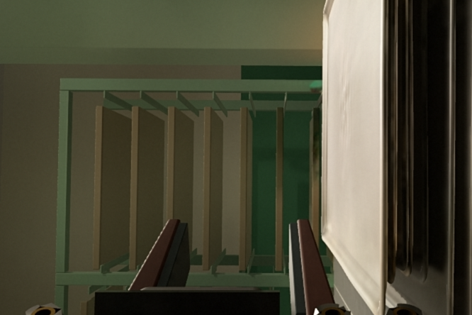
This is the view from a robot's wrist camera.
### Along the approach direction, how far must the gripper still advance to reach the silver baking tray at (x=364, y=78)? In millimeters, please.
About 277 mm, forward only.

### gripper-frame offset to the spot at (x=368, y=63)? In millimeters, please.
You'd move 89 mm to the right, 24 mm up and 264 mm forward.

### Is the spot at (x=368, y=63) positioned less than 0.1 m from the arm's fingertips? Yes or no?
no

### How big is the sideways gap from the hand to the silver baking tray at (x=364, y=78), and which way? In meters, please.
Around 0.089 m to the right.

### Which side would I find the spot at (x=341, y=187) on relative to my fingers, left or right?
I'd say right.

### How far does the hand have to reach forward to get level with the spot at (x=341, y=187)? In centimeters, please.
39.2 cm or so.

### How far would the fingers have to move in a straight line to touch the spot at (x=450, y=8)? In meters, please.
Estimated at 0.254 m.

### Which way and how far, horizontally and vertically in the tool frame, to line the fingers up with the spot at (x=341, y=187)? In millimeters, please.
To center the spot at (x=341, y=187) on the tool axis, the gripper moves 89 mm to the right and 133 mm down.

